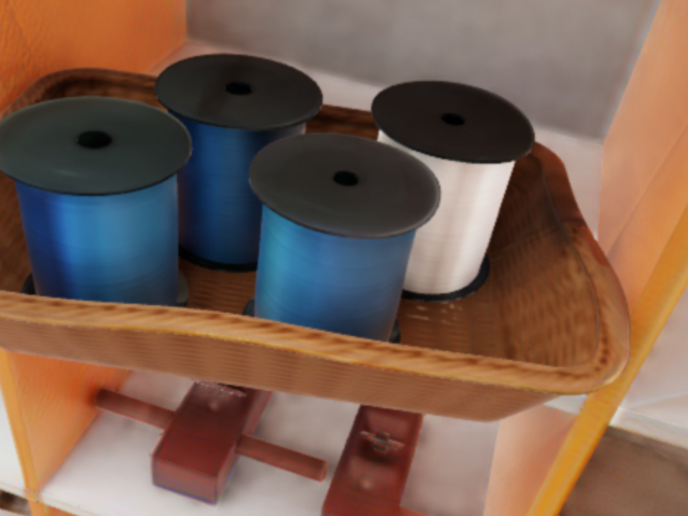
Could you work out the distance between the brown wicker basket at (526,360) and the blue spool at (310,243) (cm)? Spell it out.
fourteen centimetres
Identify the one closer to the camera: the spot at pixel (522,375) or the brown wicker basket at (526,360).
the spot at pixel (522,375)
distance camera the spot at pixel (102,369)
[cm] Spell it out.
seventy-two centimetres
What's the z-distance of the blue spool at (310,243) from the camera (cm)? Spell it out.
thirty-five centimetres
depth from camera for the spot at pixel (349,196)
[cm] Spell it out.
thirty-five centimetres
